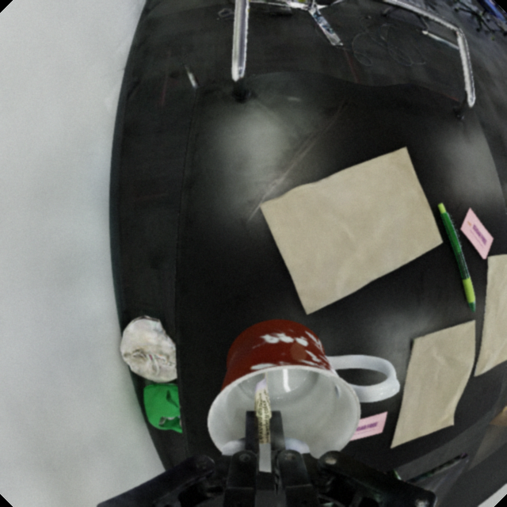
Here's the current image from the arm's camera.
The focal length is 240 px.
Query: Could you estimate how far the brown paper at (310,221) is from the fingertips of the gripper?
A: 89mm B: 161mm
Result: B: 161mm
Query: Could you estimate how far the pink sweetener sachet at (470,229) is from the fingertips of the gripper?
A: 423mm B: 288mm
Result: B: 288mm
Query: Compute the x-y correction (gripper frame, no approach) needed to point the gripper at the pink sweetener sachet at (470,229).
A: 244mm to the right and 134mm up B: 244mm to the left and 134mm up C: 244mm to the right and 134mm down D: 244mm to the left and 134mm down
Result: A: 244mm to the right and 134mm up
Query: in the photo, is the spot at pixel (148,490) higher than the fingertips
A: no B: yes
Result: A: no
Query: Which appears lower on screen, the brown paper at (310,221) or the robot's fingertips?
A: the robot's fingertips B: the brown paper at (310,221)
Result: A: the robot's fingertips
